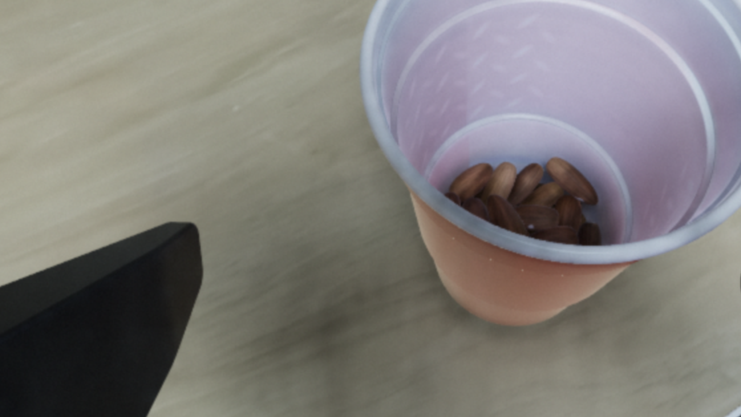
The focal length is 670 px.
Operator: The almond @ (584, 193) within 4 inches of the fingers' ends?
Robot: no
Operator: Robot, how far are your fingertips from the surface at (458, 368)? Reply in plain English.
Robot: Distance is 5.7 inches.
